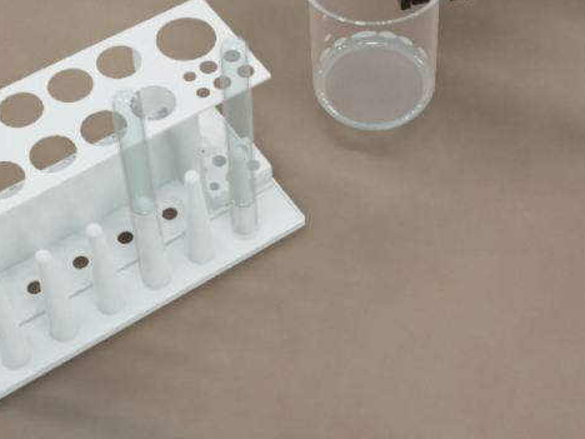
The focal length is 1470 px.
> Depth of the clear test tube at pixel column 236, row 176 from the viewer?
approximately 75.7 cm
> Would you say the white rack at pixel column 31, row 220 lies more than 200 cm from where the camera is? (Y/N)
N
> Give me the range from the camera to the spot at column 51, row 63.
approximately 88.7 cm
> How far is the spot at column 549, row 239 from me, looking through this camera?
approximately 80.4 cm
